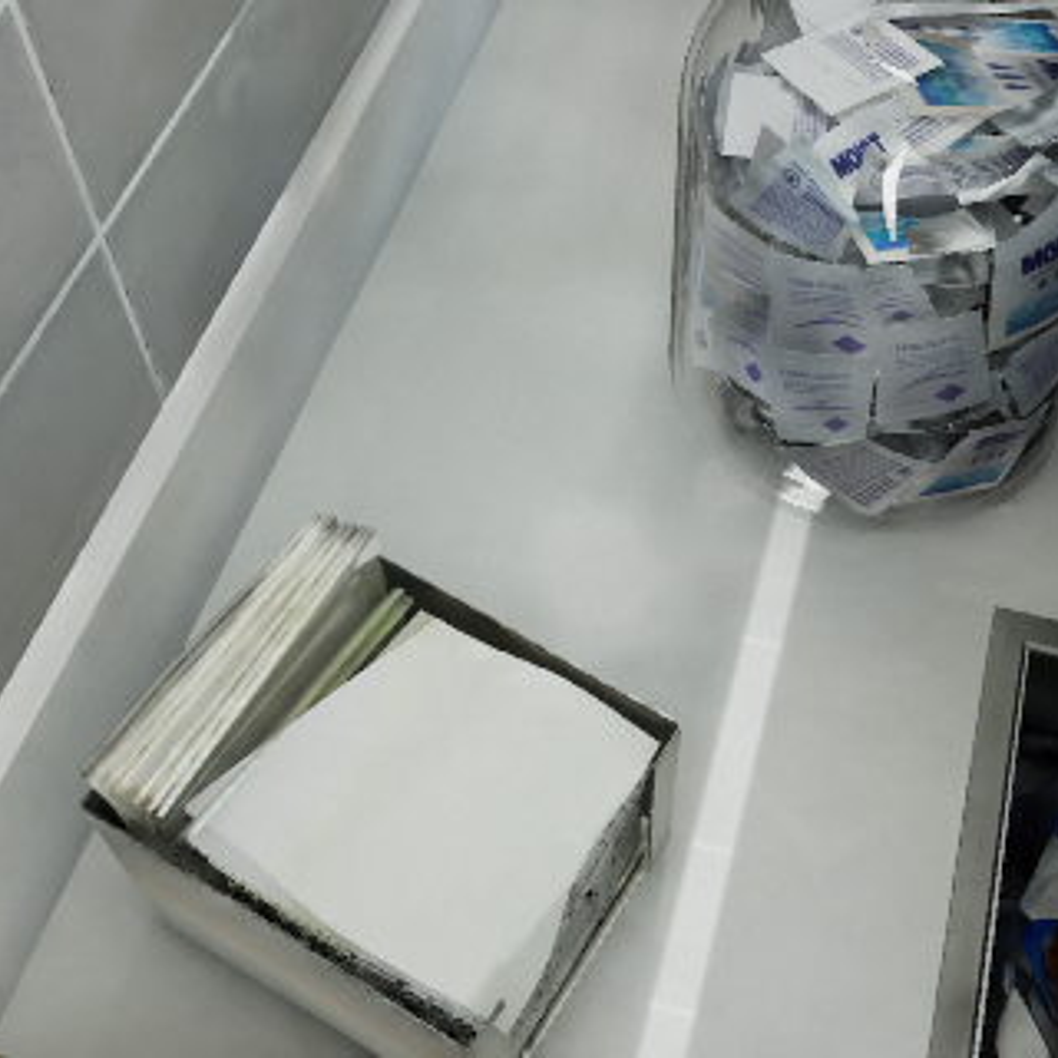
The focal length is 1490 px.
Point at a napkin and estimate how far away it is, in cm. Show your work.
Location: (461, 735)
Endpoints: (350, 940), (519, 658)
Span in the image = √((519 − 350)² + (940 − 658)²) = 329 px
Actual span ≈ 11.9 cm
Distance = focal length × actual span / span in the image = 1490 × 11.9 / 329 = 53.9 cm
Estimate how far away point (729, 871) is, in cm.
63.8
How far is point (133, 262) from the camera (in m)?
0.580
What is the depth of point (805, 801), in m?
0.658
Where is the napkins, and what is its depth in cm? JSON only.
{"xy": [269, 679], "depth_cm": 54.5}
